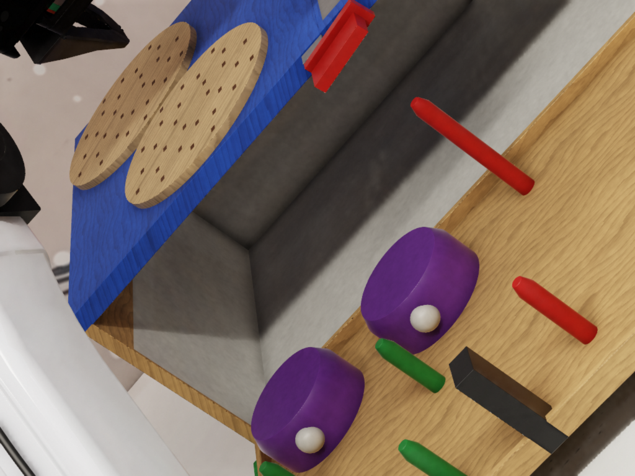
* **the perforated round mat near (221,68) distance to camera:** 110.7 cm
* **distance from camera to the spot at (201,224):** 131.9 cm
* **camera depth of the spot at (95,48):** 110.1 cm
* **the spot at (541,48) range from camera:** 114.6 cm
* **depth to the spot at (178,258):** 124.6 cm
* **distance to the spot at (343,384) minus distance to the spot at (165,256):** -18.6 cm
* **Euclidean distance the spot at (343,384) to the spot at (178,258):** 23.2 cm
